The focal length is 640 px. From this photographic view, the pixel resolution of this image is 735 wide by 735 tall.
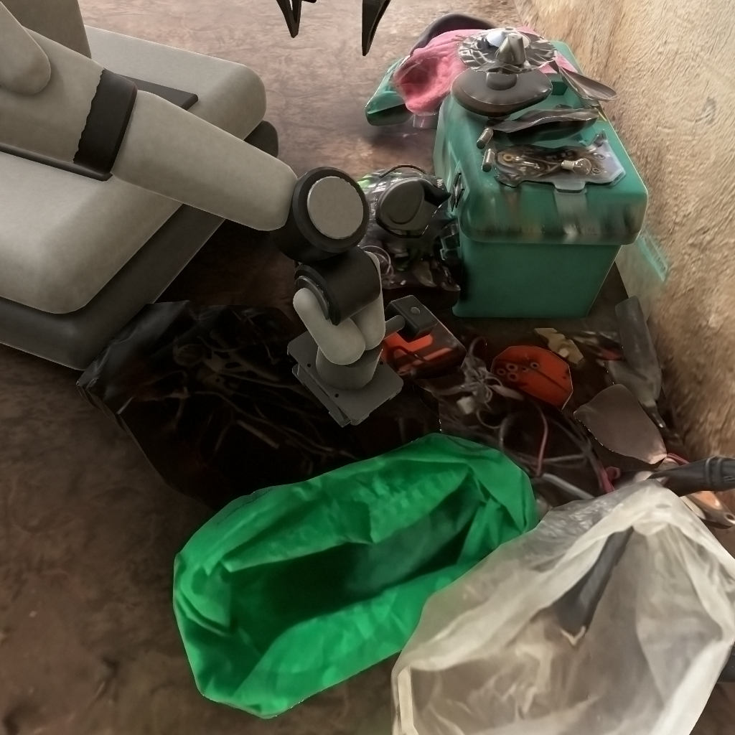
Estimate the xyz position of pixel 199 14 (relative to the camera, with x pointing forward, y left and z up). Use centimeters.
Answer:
(142.6, 37.4, 78.8)

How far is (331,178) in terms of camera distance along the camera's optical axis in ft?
1.535

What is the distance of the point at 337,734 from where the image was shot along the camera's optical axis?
536 mm

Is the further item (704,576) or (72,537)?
(72,537)

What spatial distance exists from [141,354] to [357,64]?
3.033 ft

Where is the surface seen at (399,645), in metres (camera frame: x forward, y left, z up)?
(0.510, -0.026, -0.222)

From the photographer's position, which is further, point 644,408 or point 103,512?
point 644,408

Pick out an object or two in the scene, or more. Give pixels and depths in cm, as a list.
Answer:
- green bag (275,575): 54.3 cm
- dark grey disc (499,89): 81.0 cm
- translucent parts tray (509,166): 73.8 cm

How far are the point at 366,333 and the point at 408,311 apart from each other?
9.3cm

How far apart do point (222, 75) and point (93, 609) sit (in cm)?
66.0

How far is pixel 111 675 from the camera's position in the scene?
553mm

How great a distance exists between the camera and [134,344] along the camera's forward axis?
2.229 feet

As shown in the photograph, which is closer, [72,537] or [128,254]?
[72,537]

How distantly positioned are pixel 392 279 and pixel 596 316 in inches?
12.05

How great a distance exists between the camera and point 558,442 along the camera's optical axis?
0.684 m

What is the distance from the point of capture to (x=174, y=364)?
668 mm

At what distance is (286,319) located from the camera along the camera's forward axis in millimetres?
727

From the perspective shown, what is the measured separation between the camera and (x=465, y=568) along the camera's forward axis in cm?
55.8
